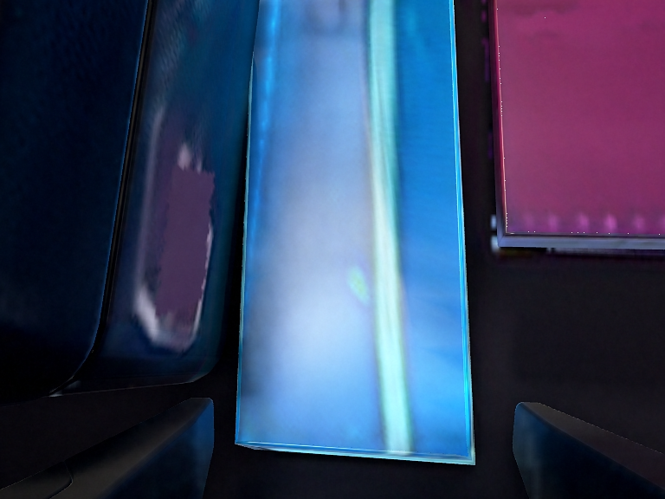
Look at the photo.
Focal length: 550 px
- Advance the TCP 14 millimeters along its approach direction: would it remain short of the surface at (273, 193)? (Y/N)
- Y.
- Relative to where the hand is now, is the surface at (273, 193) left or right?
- Looks like left.
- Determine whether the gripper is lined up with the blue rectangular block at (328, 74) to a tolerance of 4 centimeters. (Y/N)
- N.
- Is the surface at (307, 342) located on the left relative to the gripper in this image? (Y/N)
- Y.
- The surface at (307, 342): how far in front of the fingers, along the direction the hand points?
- 0.7 inches.
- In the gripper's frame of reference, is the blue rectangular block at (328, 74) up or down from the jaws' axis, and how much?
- Move the gripper 2.8 inches up.
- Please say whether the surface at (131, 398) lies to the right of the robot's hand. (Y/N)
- N.
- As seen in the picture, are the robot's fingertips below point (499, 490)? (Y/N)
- N.
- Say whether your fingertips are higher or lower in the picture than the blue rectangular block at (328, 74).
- The fingertips are lower in the picture.
